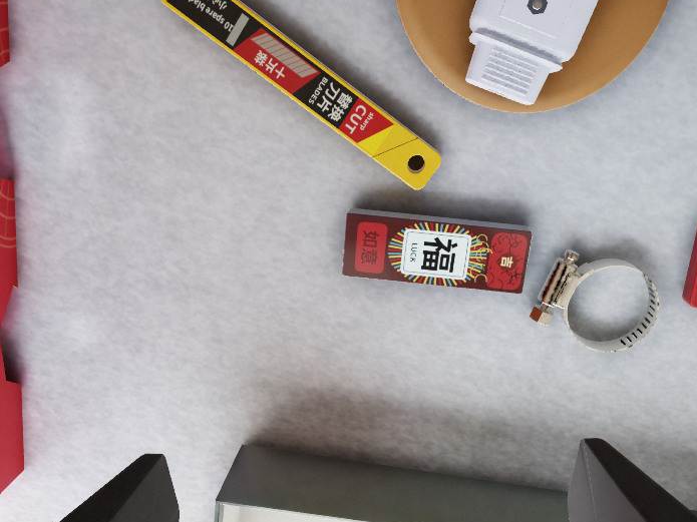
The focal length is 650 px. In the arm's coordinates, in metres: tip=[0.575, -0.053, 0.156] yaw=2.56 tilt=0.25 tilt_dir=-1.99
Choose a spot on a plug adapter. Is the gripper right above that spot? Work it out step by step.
Plug adapter: at (540, 15)
Going straight down, the gripper lands at: (396, 247)
Gap right in the picture ≈ 0.040 m
Gap up in the picture ≈ 0.073 m
Picture right, in the arm's axes = (cos(yaw), sin(yaw)) = (cos(2.56), sin(2.56)) = (-0.836, 0.549)
Picture up, in the arm's axes = (-sin(yaw), cos(yaw)) = (-0.549, -0.836)
Move = gap right × picture right + gap up × picture up = 0.040 × (-0.836, 0.549) + 0.073 × (-0.549, -0.836) = (-0.074, -0.039) m
Goal = tip + move = (0.575, -0.053) + (-0.074, -0.039) = (0.501, -0.092) m
Length of the move = √((-0.074)² + (-0.039)²) = 0.084 m
Lined up (within 0.02 m)? 0.084 ≥ 0.02, so no
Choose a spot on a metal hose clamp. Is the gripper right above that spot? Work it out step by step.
Metal hose clamp: at (562, 274)
Going straight down, the gripper lands at: (396, 247)
Gap right in the picture ≈ 0.060 m
Gap up in the picture ≈ -0.010 m
Picture right, in the arm's axes = (cos(yaw), sin(yaw)) = (cos(2.56), sin(2.56)) = (-0.836, 0.549)
Picture up, in the arm's axes = (-sin(yaw), cos(yaw)) = (-0.549, -0.836)
Move = gap right × picture right + gap up × picture up = 0.060 × (-0.836, 0.549) + (-0.010) × (-0.549, -0.836) = (-0.045, 0.041) m
Goal = tip + move = (0.575, -0.053) + (-0.045, 0.041) = (0.530, -0.012) m
Length of the move = √((-0.045)² + 0.041²) = 0.061 m
Lined up (within 0.02 m)? 0.061 ≥ 0.02, so no
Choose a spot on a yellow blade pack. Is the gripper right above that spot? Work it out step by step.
Yellow blade pack: at (267, 41)
Going straight down, the gripper lands at: (396, 247)
Gap right in the picture ≈ -0.044 m
Gap up in the picture ≈ 0.068 m
Picture right, in the arm's axes = (cos(yaw), sin(yaw)) = (cos(2.56), sin(2.56)) = (-0.836, 0.549)
Picture up, in the arm's axes = (-sin(yaw), cos(yaw)) = (-0.549, -0.836)
Move = gap right × picture right + gap up × picture up = -0.044 × (-0.836, 0.549) + 0.068 × (-0.549, -0.836) = (-0.001, -0.081) m
Goal = tip + move = (0.575, -0.053) + (-0.001, -0.081) = (0.574, -0.134) m
Length of the move = √((-0.001)² + (-0.081)²) = 0.081 m
Lined up (within 0.02 m)? 0.081 ≥ 0.02, so no
